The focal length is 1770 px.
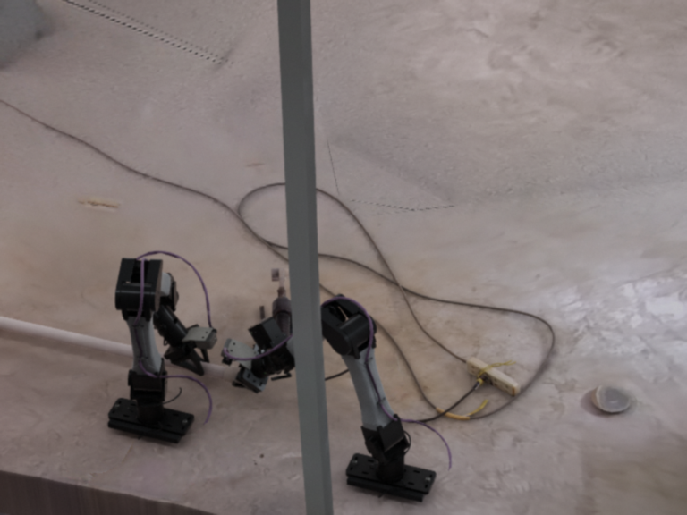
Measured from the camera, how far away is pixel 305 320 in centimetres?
317.0

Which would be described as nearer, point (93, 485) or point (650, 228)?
point (93, 485)

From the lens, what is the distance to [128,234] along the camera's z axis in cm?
482.2

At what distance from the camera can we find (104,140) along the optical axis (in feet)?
17.02

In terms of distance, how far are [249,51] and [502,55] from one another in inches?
31.39

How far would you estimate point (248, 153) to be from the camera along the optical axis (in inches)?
201.78

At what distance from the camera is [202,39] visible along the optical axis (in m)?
5.64

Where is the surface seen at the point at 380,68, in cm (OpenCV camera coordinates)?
(11.5, -58.8, 548.5)

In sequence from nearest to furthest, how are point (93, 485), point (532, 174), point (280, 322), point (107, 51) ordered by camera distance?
point (93, 485), point (280, 322), point (532, 174), point (107, 51)

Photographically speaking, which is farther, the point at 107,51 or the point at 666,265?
the point at 107,51

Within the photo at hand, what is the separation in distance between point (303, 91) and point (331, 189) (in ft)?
6.91

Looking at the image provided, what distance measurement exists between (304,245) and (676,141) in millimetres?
2340

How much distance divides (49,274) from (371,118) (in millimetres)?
1134

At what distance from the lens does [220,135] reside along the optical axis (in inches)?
204.78

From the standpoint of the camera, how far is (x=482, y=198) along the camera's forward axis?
4.93 metres

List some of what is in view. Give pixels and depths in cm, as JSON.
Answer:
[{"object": "long white pipe", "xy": [91, 341], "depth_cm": 437.3}, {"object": "cream power strip", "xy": [504, 381], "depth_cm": 427.0}, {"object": "grey round disc", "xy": [619, 398], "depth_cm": 425.5}, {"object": "long cable", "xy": [420, 295], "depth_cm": 458.4}]

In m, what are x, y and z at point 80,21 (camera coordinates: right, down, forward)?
(-0.857, -0.770, 5.744)

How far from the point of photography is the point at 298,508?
13.106 ft
